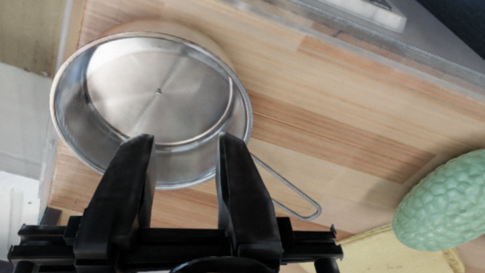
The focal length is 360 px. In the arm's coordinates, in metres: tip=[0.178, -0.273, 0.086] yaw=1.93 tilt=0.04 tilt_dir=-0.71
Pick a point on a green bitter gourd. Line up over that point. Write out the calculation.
Green bitter gourd: at (435, 207)
Where the gripper would land: (191, 79)
Error right in the picture ≈ 0.139 m
Error up in the picture ≈ -0.062 m
Picture right, in the arm's axes = (cos(yaw), sin(yaw)) = (cos(1.93), sin(1.93)) = (-0.352, 0.936)
Picture up, in the arm's axes = (-sin(yaw), cos(yaw)) = (-0.936, -0.352)
Move = error right × picture right + error up × picture up = 0.139 × (-0.352, 0.936) + (-0.062) × (-0.936, -0.352) = (0.009, 0.152) m
New position = tip + move = (0.178, -0.273) + (0.009, 0.152) = (0.187, -0.121) m
Length of the move = √(0.009² + 0.152²) = 0.152 m
Lined up before moving (within 0.02 m)? 0.152 ≥ 0.02, so no
